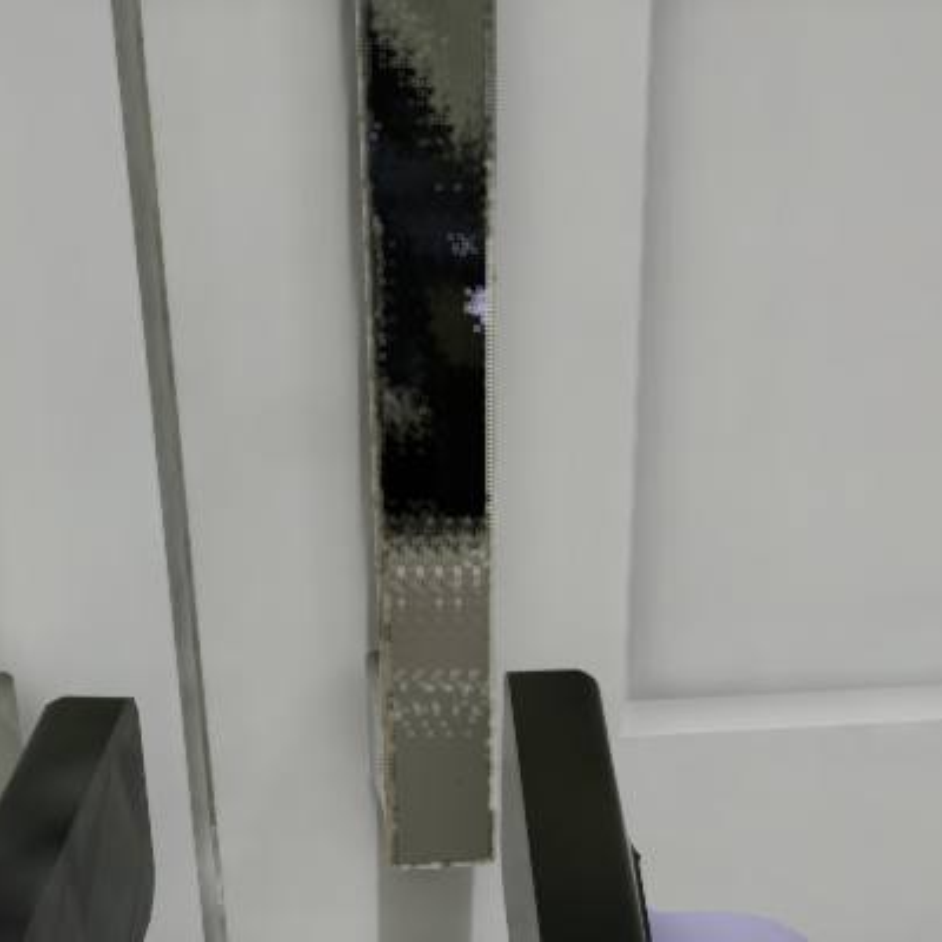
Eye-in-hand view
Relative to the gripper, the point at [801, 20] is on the right.
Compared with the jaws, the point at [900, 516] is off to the right.
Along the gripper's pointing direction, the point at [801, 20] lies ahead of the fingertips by 8 centimeters.
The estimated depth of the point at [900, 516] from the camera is 21 centimeters.
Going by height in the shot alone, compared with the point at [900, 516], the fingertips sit lower.
